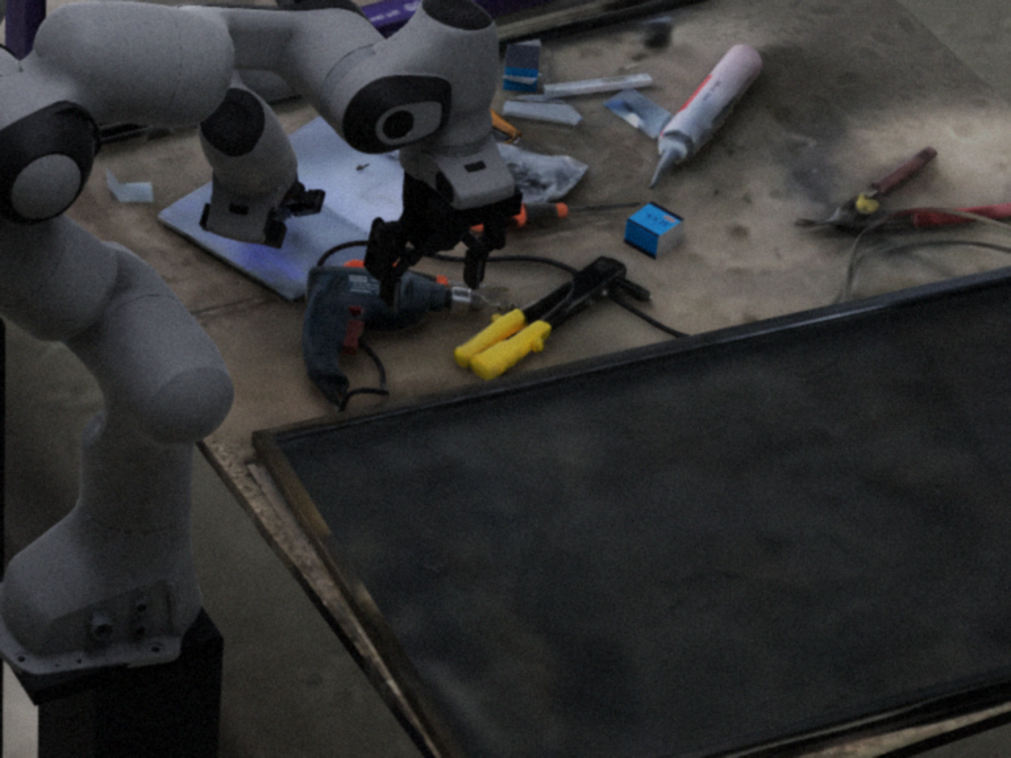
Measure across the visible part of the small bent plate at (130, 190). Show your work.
Physical size ≈ 5.8 cm
Edges: (106, 181), (153, 198)
Size in the image = √((153 - 106)² + (198 - 181)²) = 50 px
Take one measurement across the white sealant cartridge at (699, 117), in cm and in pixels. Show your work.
Physical size ≈ 4.8 cm
Edges: (684, 105), (715, 130)
Size in the image = √((715 - 684)² + (130 - 105)²) = 40 px
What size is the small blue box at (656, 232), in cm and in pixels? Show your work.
Physical size ≈ 6.6 cm
Edges: (630, 217), (677, 244)
Size in the image = √((677 - 630)² + (244 - 217)²) = 54 px
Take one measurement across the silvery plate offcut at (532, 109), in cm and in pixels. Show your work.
Physical size ≈ 9.4 cm
Edges: (504, 106), (581, 116)
Size in the image = √((581 - 504)² + (116 - 106)²) = 78 px
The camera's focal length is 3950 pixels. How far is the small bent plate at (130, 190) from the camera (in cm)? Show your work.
Distance from the camera = focal length × physical size / size in the image = 3950 × 5.8 / 50 = 458.2 cm
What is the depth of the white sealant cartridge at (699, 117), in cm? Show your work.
Distance from the camera = focal length × physical size / size in the image = 3950 × 4.8 / 40 = 474.0 cm
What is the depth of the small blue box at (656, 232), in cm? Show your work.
Distance from the camera = focal length × physical size / size in the image = 3950 × 6.6 / 54 = 482.8 cm
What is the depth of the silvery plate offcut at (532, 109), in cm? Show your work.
Distance from the camera = focal length × physical size / size in the image = 3950 × 9.4 / 78 = 476.0 cm
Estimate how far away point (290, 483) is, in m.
4.143
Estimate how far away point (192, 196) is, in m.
4.548
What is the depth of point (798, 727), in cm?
392.2
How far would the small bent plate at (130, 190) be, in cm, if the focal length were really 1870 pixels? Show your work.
Distance from the camera = focal length × physical size / size in the image = 1870 × 5.8 / 50 = 216.9 cm
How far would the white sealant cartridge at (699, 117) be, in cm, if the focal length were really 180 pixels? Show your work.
Distance from the camera = focal length × physical size / size in the image = 180 × 4.8 / 40 = 21.6 cm
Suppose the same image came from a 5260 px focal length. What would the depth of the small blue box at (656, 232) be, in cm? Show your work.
Distance from the camera = focal length × physical size / size in the image = 5260 × 6.6 / 54 = 642.9 cm
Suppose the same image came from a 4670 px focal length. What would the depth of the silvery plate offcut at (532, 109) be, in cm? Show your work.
Distance from the camera = focal length × physical size / size in the image = 4670 × 9.4 / 78 = 562.8 cm
